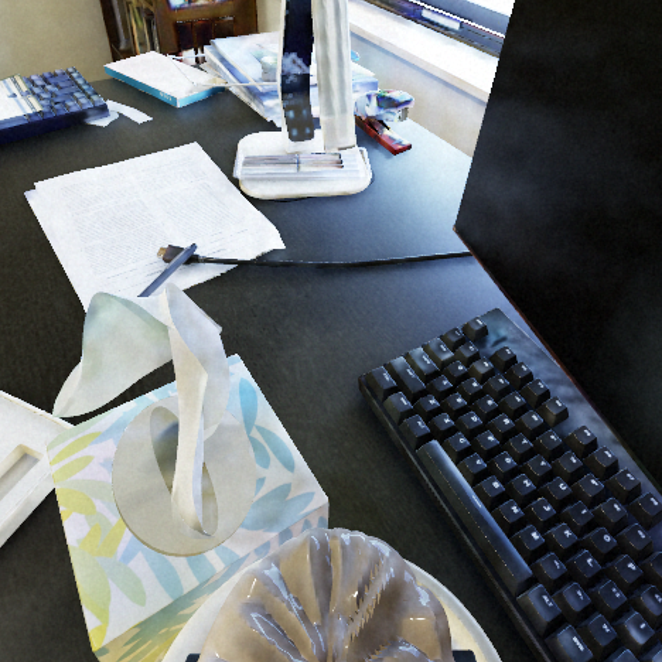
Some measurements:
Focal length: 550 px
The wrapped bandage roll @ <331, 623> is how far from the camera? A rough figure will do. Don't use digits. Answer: Eleven centimetres
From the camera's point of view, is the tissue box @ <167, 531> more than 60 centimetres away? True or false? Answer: False
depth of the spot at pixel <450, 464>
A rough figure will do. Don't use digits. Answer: Forty-two centimetres
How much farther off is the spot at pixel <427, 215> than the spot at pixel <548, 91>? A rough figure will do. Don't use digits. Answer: Thirty-four centimetres
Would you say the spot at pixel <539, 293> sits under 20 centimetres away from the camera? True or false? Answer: False
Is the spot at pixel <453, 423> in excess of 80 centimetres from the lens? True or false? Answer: False
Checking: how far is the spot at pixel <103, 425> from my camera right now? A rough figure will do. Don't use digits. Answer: Thirty-two centimetres
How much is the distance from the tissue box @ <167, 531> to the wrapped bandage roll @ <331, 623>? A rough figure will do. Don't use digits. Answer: Nineteen centimetres
